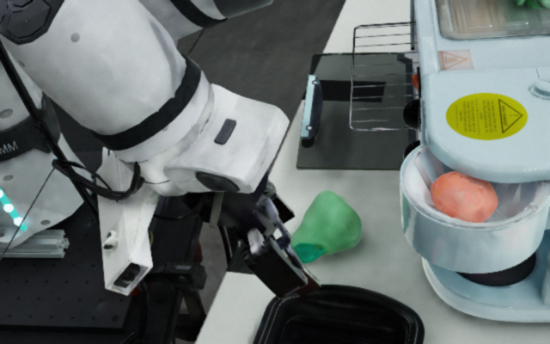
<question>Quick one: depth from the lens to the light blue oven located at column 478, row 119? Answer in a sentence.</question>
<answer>It's about 22.8 in away.</answer>
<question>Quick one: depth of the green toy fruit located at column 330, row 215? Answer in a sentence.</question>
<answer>It's about 28.7 in away.</answer>
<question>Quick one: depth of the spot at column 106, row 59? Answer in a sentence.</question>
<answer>It's about 16.8 in away.</answer>
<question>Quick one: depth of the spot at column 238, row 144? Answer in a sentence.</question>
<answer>It's about 18.8 in away.</answer>
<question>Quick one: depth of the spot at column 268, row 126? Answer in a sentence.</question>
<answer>It's about 18.9 in away.</answer>
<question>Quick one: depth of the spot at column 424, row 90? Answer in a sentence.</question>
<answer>It's about 24.5 in away.</answer>
